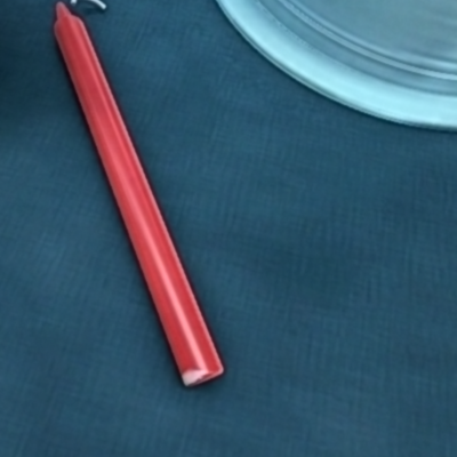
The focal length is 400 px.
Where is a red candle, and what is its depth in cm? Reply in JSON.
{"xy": [206, 361], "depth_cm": 13.6}
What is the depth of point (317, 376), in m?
0.152
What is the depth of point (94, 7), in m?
0.214
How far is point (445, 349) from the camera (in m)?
0.160
